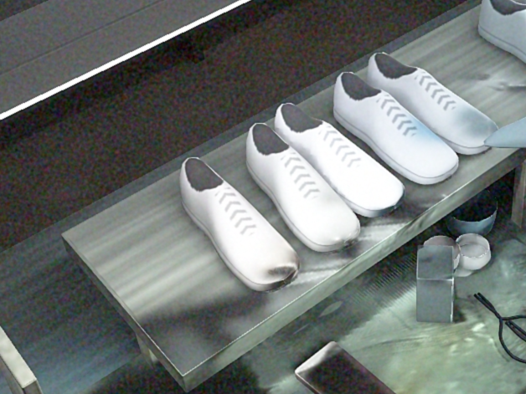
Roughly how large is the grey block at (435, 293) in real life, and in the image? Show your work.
Real size ≈ 13.4 cm
Edges: (435, 245), (435, 322)
Size in pixels = 322 - 245 = 77 px
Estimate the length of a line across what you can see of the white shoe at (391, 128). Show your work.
Real size ≈ 9.2 cm
Edges: (373, 151), (407, 111)
Size in pixels = sqrt((407 - 373)^2 + (151 - 111)^2) = 52 px
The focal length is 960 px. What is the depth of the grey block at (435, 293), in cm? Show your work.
Depth = focal length * real size / size in pixels = 960 * 13.4 / 77 = 167.1 cm
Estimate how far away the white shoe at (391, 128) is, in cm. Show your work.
Depth = focal length * real size / size in pixels = 960 * 9.2 / 52 = 169.8 cm
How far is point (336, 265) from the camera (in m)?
1.489
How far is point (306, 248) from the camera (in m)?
1.524
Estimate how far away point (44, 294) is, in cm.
177.9
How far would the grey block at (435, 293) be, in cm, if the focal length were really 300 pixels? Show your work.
Depth = focal length * real size / size in pixels = 300 * 13.4 / 77 = 52.2 cm
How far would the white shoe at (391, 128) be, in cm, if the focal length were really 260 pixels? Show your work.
Depth = focal length * real size / size in pixels = 260 * 9.2 / 52 = 46.0 cm
